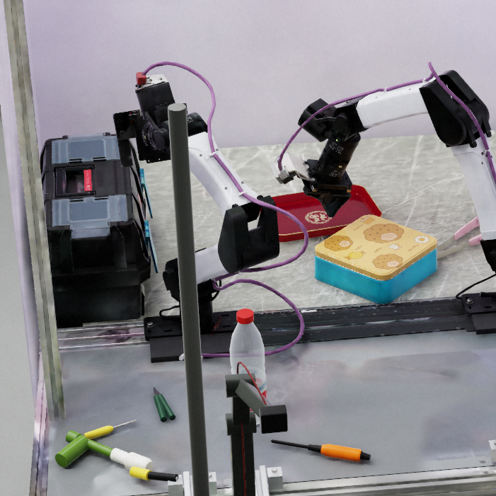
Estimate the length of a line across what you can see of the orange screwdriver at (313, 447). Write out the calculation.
Physical span ≈ 18.0 cm
Edges: (270, 440), (370, 457)
Span in the image = √((370 − 270)² + (457 − 440)²) = 101 px
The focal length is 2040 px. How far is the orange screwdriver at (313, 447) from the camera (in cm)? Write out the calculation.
Depth = focal length × physical span / span in the image = 2040 × 18.0 / 101 = 363.6 cm
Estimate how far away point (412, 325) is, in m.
3.86
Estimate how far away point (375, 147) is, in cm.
451.4
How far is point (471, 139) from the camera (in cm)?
376.5
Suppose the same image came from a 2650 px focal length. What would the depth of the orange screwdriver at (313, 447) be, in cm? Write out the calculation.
Depth = focal length × physical span / span in the image = 2650 × 18.0 / 101 = 472.3 cm
